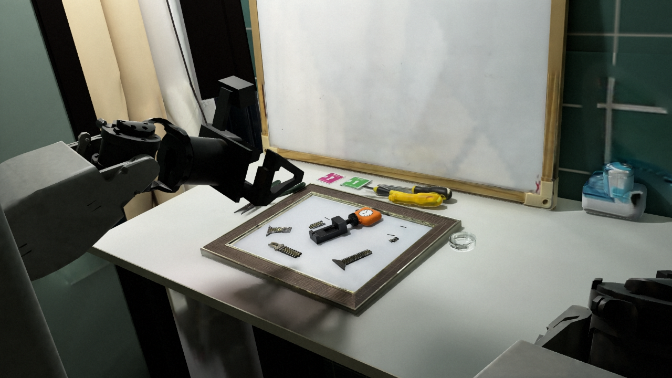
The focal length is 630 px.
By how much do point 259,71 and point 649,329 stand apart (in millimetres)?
1058

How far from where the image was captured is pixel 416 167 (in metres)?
1.085

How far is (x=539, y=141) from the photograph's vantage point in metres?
0.928

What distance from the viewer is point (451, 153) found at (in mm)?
1031

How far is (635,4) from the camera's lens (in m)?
0.813

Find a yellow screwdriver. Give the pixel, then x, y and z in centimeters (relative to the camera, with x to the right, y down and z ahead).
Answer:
(432, 202), at (15.4, 2.2, 99.3)

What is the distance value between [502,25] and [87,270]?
2.682ft

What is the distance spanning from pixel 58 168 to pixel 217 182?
190 millimetres

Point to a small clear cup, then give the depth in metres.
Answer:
(468, 239), 0.895 metres

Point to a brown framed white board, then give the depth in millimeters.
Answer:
(424, 233), 923 millimeters

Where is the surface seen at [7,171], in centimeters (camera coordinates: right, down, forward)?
(-32.2, -1.7, 61.2)

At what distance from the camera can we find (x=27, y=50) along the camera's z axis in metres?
0.978

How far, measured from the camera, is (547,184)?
93.6 centimetres

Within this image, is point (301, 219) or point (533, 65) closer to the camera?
point (533, 65)

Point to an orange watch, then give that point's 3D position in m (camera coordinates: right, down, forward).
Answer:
(371, 217), at (0.055, 0.044, 0.963)

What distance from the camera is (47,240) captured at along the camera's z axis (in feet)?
1.962

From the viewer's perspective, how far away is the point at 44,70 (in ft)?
3.296

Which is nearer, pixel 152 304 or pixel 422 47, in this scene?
pixel 422 47

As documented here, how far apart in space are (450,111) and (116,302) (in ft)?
2.331

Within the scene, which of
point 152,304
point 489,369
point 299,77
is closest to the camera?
point 489,369

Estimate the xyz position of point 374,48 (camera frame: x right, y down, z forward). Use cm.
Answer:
(6.5, -24.1, 106.8)
